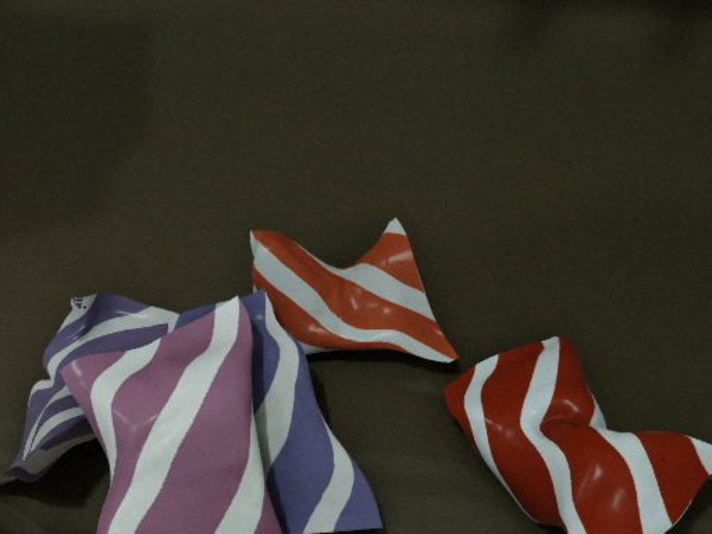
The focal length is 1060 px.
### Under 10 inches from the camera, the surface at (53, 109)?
no

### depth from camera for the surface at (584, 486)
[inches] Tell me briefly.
Its depth is about 16.1 inches.

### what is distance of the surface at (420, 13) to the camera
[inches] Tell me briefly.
Its depth is about 23.9 inches.

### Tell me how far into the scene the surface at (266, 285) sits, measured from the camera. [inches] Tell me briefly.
18.7 inches.

